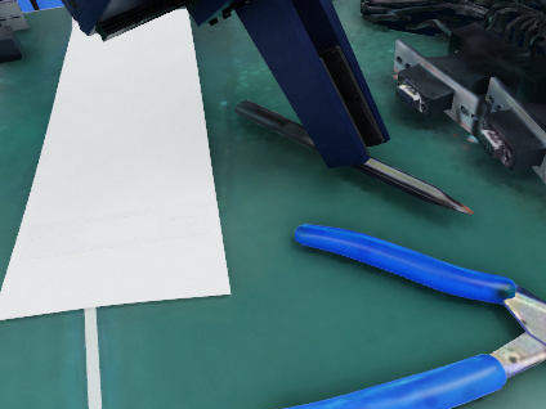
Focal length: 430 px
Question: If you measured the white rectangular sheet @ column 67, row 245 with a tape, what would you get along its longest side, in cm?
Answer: 8.5 centimeters

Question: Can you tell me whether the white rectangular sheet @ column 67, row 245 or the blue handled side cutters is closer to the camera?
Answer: The blue handled side cutters

